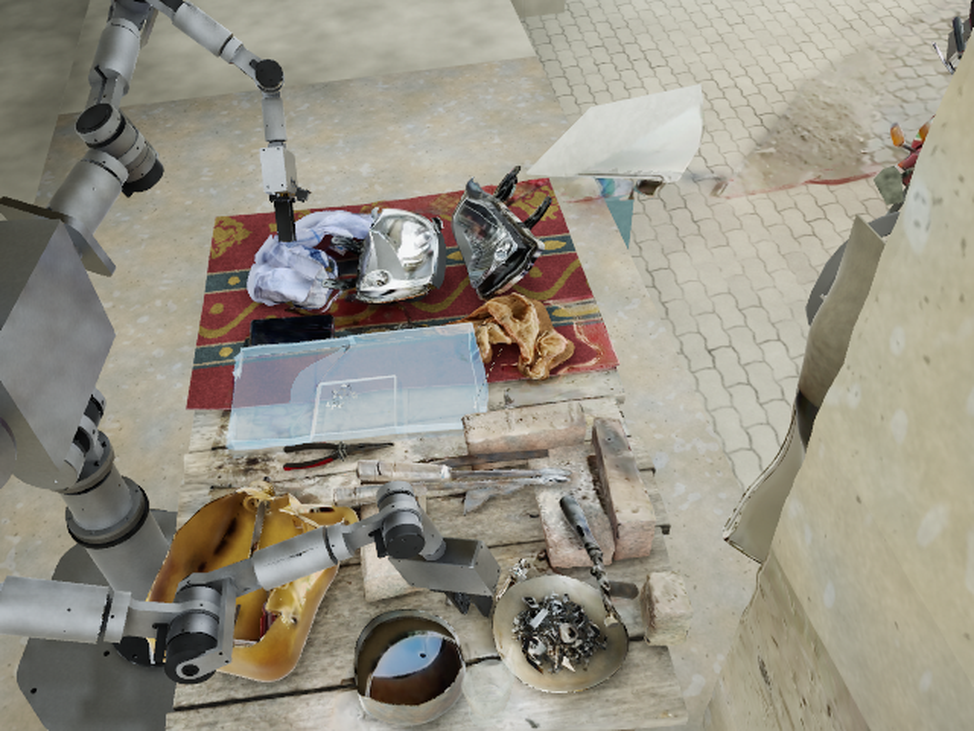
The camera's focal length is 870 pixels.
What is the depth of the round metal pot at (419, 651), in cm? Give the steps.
Real size ≈ 16.5 cm
Edges: (409, 609), (409, 724)
Size in pixels = 724 − 609 = 115 px
Distance = focal length × real size / size in pixels = 870 × 16.5 / 115 = 124.8 cm
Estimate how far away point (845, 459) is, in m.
0.806
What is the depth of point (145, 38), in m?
1.676
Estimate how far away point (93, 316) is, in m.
1.405
